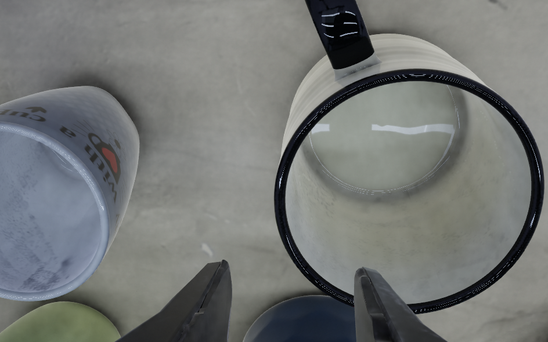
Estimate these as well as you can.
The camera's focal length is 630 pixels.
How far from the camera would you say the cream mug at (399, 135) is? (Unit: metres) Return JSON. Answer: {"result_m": 0.285}
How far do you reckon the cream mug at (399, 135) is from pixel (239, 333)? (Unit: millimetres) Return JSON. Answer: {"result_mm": 141}
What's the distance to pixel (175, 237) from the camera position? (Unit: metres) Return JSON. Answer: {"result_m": 0.320}
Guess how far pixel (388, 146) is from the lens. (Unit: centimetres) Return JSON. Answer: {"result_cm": 28.7}
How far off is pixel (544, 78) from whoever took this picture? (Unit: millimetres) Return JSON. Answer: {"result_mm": 278}
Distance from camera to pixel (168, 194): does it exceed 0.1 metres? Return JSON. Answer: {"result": true}
